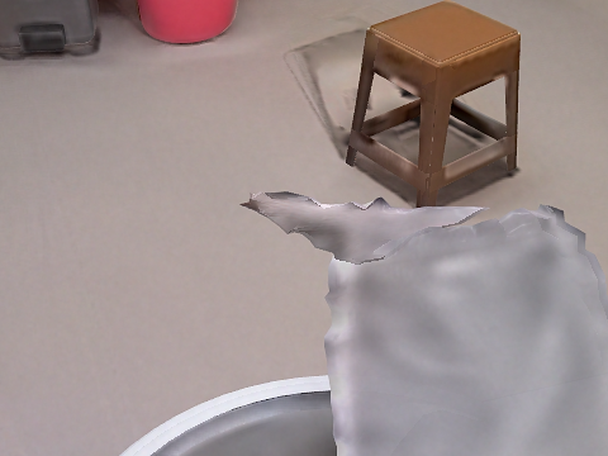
(1) How far is the point at column 236, row 280 from me, looking through this camera?
Solution: The scene depth at the point at column 236, row 280 is 1.95 m.
(2) For this image, determine the depth of the crumpled bag near column 466, row 381.
Solution: The depth of the crumpled bag near column 466, row 381 is 0.30 m.
(3) Which object has the greater depth, the point at column 275, row 247 or the point at column 234, row 352?
Solution: Out of the point at column 275, row 247 and the point at column 234, row 352, the one further from the camera is the point at column 275, row 247.
(4) Depth reading at the point at column 143, row 238?
Solution: Looking through the camera, the point at column 143, row 238 is about 2.07 m away.
(5) Tell me the distance from the viewpoint to the point at column 261, row 224.
Solution: The camera's distance to the point at column 261, row 224 comes out to 2.11 m.
(6) How much distance separates the camera from the point at column 221, row 308?
Solution: The scene depth at the point at column 221, row 308 is 1.87 m.
(7) The point at column 91, row 272 is how far from the camera?
Solution: From the viewpoint of this photo, the point at column 91, row 272 is 1.97 m away.
